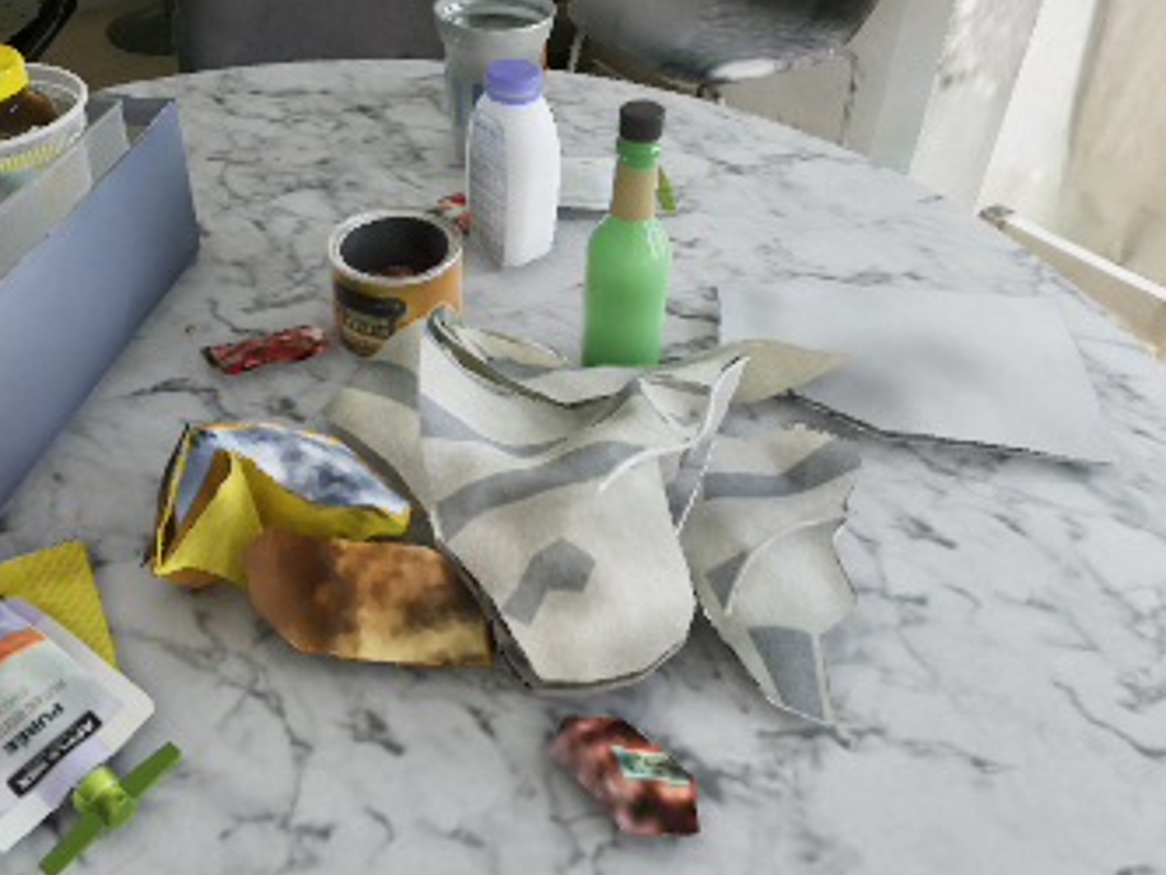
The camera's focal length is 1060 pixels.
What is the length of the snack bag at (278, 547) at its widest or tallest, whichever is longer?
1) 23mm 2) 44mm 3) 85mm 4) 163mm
4)
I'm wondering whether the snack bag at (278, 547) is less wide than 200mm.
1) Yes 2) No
1)
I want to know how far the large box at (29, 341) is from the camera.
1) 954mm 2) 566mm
2)
